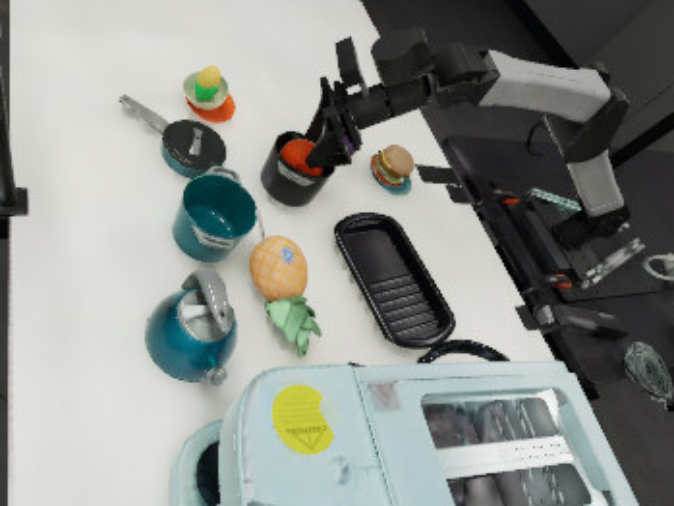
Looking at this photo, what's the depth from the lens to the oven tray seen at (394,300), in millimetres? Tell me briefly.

888 mm or so.

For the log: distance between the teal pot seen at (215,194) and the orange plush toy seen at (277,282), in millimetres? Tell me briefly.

Around 177 mm.

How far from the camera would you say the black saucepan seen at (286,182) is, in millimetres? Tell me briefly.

819 mm.

